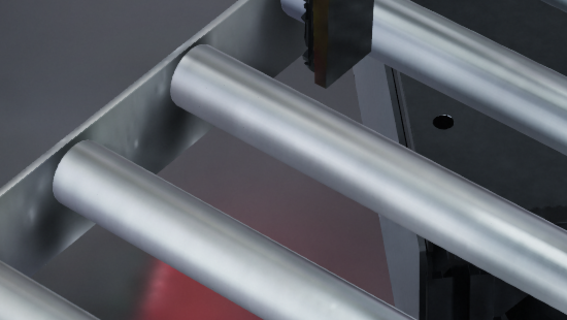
Which is nearer to us in this shot, the point at [32, 313] or the point at [356, 71]? Use a full sentence.
Between the point at [32, 313] and the point at [356, 71], the one closer to the camera is the point at [32, 313].
Is the point at [321, 38] nearer to the camera than the silver roller conveyor at [97, 178], or the other way round? Use a full sentence.
In the comparison between the silver roller conveyor at [97, 178] and the point at [321, 38], the closer to the camera is the point at [321, 38].
If I'm looking through this camera, how far away is the point at [171, 150]? Use a full sentence.
The distance from the camera to the point at [171, 150] is 114.2 cm.
The point at [263, 131] is less than 64 cm from camera, true? Yes or no?
no
What's the depth of the point at [377, 34] in this frame? Use a full sentence.
The camera's distance to the point at [377, 34] comes out to 112.5 cm.
What's the range from the camera to the point at [268, 118]? Use a full sentence.
The distance between the lens and the point at [268, 118] is 108.9 cm.
